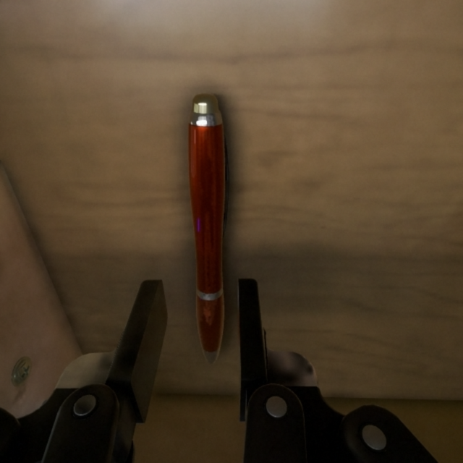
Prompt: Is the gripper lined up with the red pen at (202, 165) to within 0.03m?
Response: no

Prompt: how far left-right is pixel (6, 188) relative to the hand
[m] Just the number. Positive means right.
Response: -0.076

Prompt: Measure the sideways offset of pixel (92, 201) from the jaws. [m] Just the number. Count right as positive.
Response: -0.046

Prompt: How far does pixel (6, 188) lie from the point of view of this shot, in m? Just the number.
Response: 0.117

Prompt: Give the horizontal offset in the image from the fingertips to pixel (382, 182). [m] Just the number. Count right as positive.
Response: +0.068

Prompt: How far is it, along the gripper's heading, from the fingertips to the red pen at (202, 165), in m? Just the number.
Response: 0.017

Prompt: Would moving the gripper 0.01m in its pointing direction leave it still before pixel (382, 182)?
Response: yes

